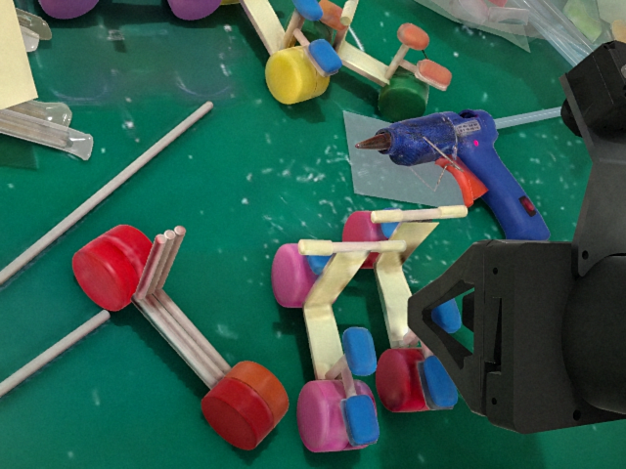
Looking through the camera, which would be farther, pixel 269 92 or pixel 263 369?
pixel 269 92

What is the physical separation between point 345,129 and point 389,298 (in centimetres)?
13.5

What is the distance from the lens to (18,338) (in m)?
0.314

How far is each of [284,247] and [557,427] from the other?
0.548 feet

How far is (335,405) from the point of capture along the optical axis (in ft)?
1.092

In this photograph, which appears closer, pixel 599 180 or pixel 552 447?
pixel 599 180

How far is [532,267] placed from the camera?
251 mm

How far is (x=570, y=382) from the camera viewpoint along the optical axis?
259 millimetres

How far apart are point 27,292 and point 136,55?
161 millimetres

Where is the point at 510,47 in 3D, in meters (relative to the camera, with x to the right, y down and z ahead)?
(0.165, -0.157, 0.614)

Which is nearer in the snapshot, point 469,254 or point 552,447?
point 469,254

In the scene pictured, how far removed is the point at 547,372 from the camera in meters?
0.254

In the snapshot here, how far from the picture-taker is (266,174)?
423 mm

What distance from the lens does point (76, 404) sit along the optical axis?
0.313m

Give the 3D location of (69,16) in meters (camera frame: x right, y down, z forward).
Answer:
(-0.134, -0.121, 0.405)

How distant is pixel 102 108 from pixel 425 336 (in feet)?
0.681

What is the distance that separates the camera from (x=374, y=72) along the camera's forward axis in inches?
18.79

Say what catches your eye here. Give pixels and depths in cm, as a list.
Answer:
- long stick (76,217): 34.8 cm
- toy scooter (324,272): 34.7 cm
- blue hot glue gun (512,206): 48.3 cm
- glue stick (538,114): 56.6 cm
